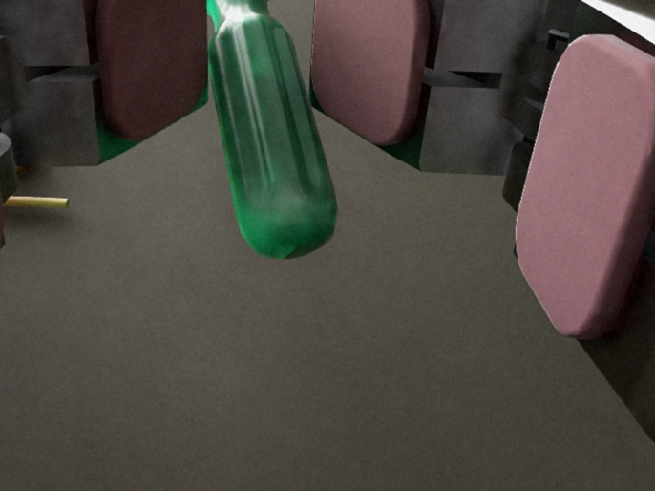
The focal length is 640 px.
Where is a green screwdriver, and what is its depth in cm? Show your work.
Location: (272, 137)
Endpoints: (215, 106), (306, 88)
Apparent span = sqrt((306 - 215)^2 + (106 - 88)^2) = 93 px
Physical span: about 1.9 cm
Distance from the camera = focal length * physical span / apparent span = 640 * 1.9 / 93 = 13.1 cm
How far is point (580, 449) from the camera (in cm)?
16.1
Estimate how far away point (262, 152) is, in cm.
12.1
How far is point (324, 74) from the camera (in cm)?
12.6
